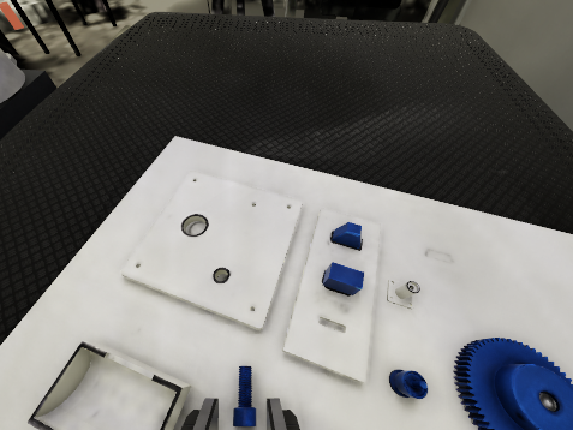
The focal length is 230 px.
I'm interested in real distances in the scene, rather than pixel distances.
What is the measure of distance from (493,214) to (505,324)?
0.11 meters

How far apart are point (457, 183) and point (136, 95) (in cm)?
39.7

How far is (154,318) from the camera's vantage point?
0.14 metres

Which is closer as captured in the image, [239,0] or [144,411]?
[144,411]

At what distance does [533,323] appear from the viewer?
0.18 m

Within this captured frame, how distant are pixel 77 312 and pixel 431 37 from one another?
63.7 centimetres

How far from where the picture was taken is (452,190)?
25.7 cm

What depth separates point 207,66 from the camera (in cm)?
35.7

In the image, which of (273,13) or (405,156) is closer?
(405,156)

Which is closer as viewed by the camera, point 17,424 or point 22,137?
point 17,424

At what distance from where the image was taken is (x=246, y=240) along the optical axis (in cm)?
17.4

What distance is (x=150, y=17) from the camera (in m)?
0.45

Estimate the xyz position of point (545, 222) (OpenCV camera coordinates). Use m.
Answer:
(0.222, 0.011, 0.246)

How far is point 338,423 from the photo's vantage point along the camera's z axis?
12.5 cm

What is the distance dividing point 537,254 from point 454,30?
0.47 metres

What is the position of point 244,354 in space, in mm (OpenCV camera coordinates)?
(-30, 91, 136)

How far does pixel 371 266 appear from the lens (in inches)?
7.00
